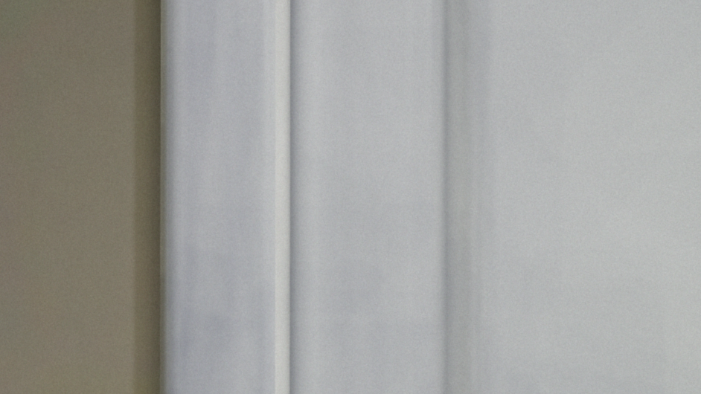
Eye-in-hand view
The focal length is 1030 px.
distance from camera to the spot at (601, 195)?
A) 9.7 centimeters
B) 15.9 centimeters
B
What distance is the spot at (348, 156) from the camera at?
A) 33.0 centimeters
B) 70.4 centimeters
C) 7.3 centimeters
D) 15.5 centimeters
D
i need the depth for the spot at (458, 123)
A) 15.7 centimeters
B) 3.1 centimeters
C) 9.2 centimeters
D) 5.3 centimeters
A
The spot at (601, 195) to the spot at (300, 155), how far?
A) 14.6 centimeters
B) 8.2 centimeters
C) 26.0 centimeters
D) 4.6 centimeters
D
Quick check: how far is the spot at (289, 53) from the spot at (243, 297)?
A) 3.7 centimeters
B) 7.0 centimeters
A
